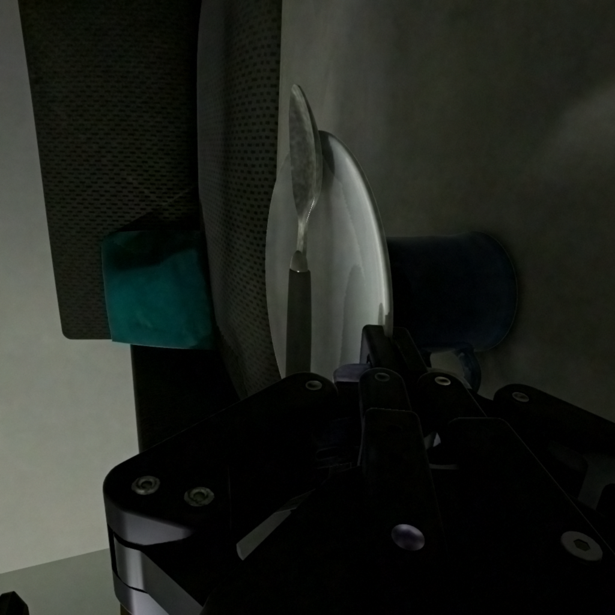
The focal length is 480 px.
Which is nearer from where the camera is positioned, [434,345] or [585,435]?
[585,435]

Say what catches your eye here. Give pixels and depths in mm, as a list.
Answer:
- spoon (304,200): 211 mm
- teal cushion (164,313): 964 mm

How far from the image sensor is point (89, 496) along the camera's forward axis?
5.082ft

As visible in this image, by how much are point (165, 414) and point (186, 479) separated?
0.874 m

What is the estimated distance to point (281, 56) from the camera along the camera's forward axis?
1.634ft

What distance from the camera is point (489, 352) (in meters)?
0.245

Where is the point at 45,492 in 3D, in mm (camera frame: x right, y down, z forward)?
(-808, 573, 1492)

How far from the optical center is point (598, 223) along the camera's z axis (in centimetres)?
18.3

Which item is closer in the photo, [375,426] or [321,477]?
[375,426]

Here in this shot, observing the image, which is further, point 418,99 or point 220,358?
point 220,358

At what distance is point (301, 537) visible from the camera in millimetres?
78

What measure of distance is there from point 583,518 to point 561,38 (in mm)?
190

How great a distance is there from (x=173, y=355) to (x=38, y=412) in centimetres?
56.5

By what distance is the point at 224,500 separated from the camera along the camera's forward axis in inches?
3.24

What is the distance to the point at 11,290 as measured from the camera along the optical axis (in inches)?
49.90

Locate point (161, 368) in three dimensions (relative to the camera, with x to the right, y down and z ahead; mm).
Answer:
(-326, 136, 1076)

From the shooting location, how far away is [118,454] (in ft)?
5.037

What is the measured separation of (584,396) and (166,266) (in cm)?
87.7
